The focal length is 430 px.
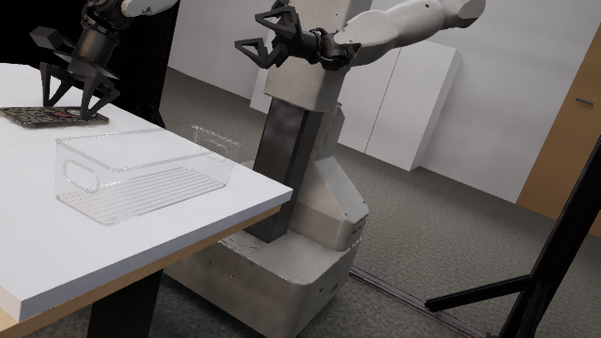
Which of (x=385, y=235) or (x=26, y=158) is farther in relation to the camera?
(x=385, y=235)

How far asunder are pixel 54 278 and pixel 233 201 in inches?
11.78

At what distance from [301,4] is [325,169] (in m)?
0.53

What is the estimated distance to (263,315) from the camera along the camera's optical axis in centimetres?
116.7

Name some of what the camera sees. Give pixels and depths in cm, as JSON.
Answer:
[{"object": "rounded rectangular slab", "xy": [42, 119], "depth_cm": 71.6}, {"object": "clear plastic bin", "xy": [159, 173], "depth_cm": 52.4}]

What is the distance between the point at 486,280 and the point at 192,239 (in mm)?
1929

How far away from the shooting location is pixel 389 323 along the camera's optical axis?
4.950 feet

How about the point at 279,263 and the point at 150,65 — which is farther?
the point at 150,65

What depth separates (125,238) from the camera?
0.47 metres

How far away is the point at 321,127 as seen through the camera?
1414 mm

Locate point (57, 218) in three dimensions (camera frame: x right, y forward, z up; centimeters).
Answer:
(-26.6, 47.3, -5.4)

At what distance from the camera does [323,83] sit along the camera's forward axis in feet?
3.70

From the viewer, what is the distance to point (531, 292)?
1442 mm

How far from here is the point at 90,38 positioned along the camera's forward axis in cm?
77.0

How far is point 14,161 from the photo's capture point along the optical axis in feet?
1.87

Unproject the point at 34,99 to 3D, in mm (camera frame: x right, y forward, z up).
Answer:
(-516, 835, 134)

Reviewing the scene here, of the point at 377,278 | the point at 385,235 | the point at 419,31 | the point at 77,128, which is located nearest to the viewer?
the point at 77,128

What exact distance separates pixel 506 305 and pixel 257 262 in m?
1.32
